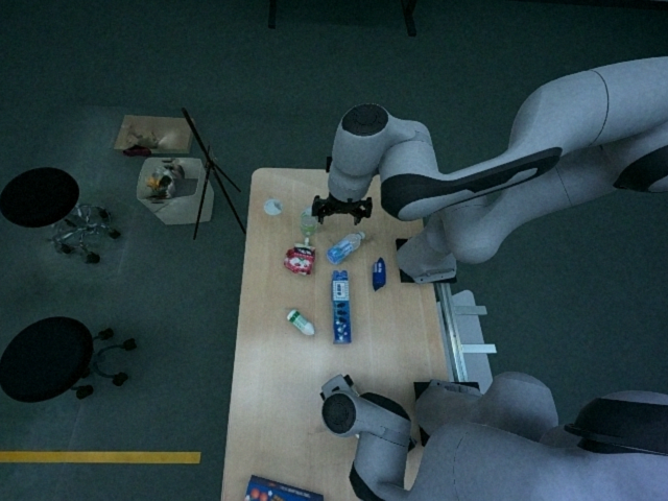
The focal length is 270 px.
Query: Tell me how far it is between the clear bottle seen at [338, 251] and the blue cookie package seen at [340, 303]. No need to be exact. Tell me briefly.
Result: Around 7 inches, point to point.
Query: How far away from the viewer does the clear bottle seen at [338, 251] sit? No need to be exact. Answer in a sentence.
Result: The clear bottle seen at [338, 251] sits about 38 inches away.
Query: Depth to the blue cookie package seen at [340, 303], please. No need to be exact. Answer in a sentence.
Result: The camera is 36 inches from the blue cookie package seen at [340, 303].
